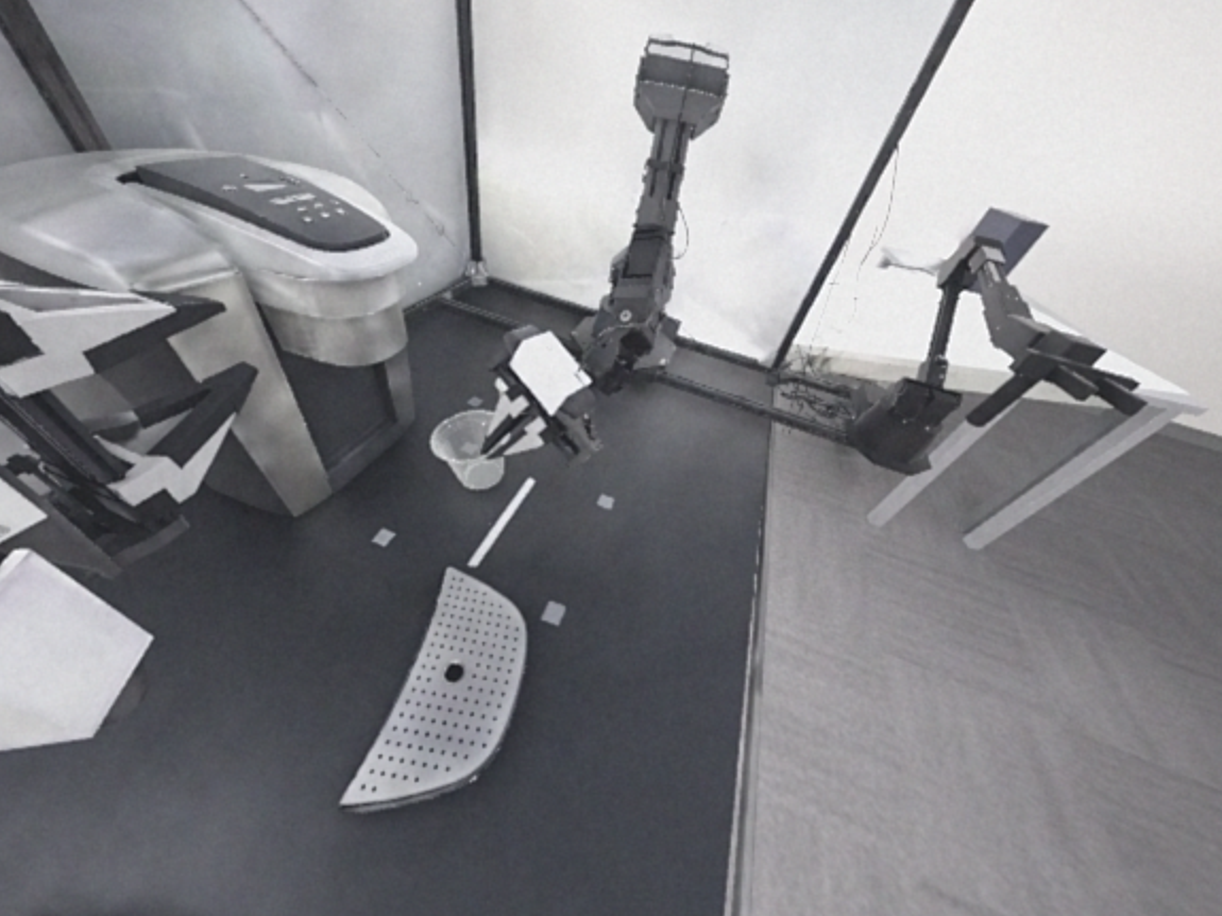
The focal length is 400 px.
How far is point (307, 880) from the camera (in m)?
0.271
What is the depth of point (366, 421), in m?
0.521
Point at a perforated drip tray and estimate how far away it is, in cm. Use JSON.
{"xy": [409, 755], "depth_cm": 30.2}
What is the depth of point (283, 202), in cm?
30.7
